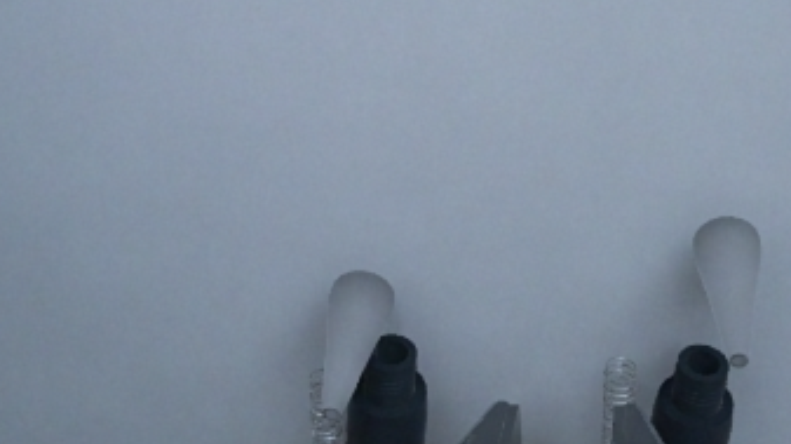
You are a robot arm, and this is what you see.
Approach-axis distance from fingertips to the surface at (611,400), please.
6 millimeters.
